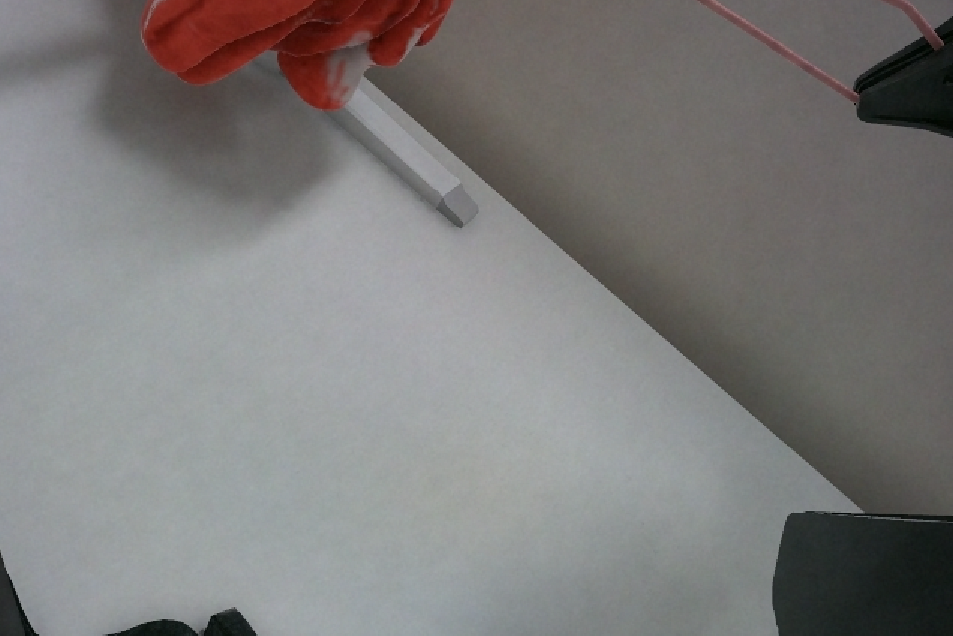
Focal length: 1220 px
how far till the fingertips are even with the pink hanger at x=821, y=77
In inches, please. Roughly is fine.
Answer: 15 inches
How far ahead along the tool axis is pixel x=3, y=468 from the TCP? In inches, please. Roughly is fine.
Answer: 12 inches
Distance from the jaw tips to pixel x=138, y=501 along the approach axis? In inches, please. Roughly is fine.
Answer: 12 inches
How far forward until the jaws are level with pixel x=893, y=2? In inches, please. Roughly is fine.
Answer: 15 inches
